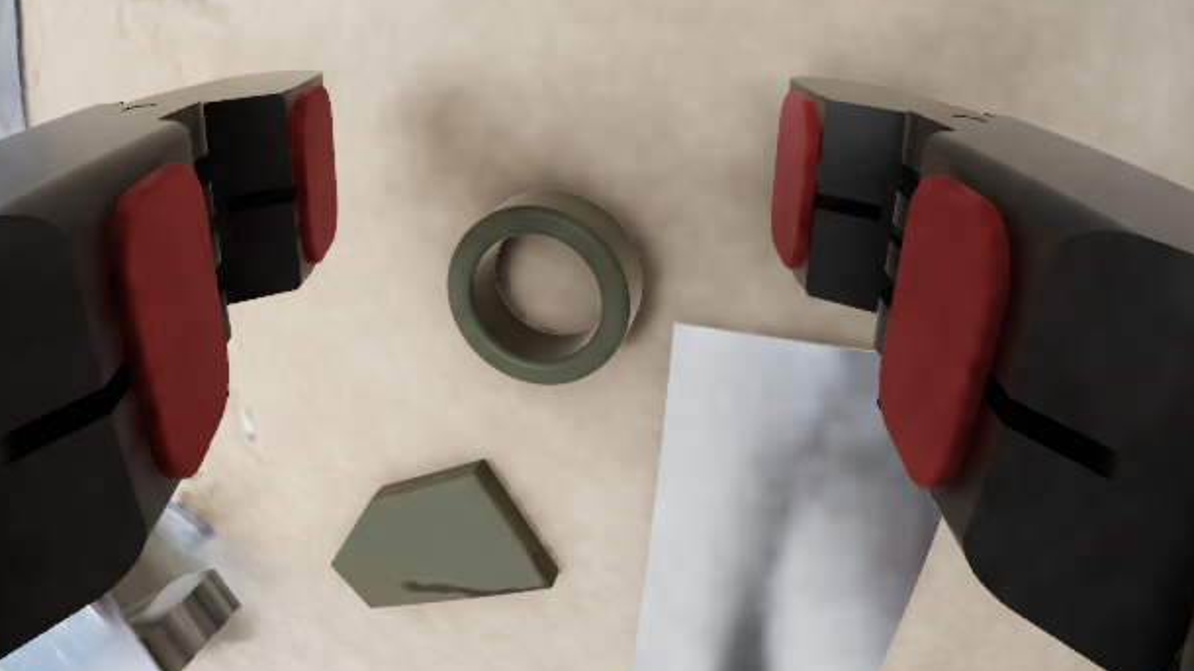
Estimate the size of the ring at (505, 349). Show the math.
Physical size ≈ 5.6 cm
Edge pixels: (477, 355), (614, 219)
Size in the image = √((614 − 477)² + (355 − 219)²) = 193 px
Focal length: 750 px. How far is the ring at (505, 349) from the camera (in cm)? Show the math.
Depth = focal length × physical size / size in the image = 750 × 5.6 / 193 = 21.8 cm
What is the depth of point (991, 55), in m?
0.167
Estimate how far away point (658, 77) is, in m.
0.198
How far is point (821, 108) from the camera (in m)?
0.129
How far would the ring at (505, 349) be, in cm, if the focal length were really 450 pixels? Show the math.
Depth = focal length × physical size / size in the image = 450 × 5.6 / 193 = 13.1 cm
